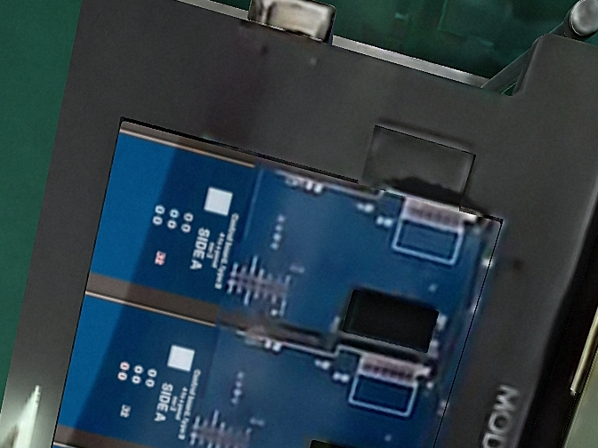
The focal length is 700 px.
Tell me the distance from the viewpoint to the spot at pixel (175, 276).
~19.5cm.
Give the depth of the spot at pixel (568, 148) relative to the camera.
~19.2cm.
What's the distance to the spot at pixel (191, 406) from the camera position?
~19.7cm.
The spot at pixel (327, 127) — depth?
~19.3cm.
